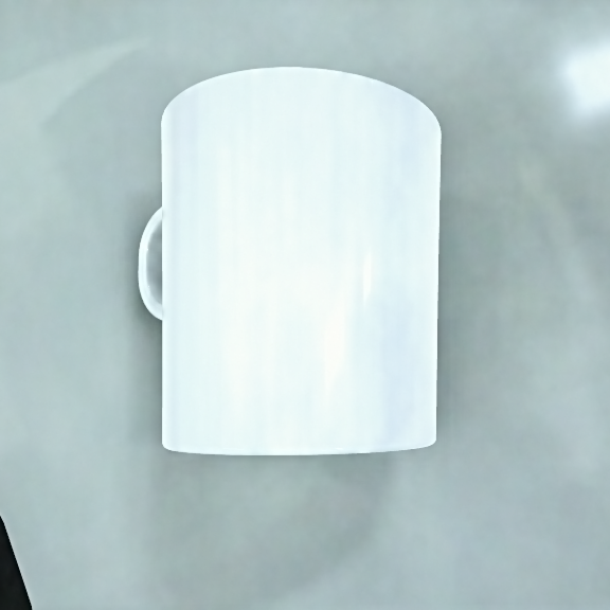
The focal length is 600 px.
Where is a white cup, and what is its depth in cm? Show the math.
Position in the image: (259, 254)
Edges: (285, 455), (292, 66)
Apparent span = √((292 − 285)² + (455 − 66)²) = 389 px
True span ≈ 7.9 cm
Distance = focal length × true span / apparent span = 600 × 7.9 / 389 = 12.2 cm
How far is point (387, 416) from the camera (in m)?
0.124
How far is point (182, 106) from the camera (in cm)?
13.4
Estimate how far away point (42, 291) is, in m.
0.197
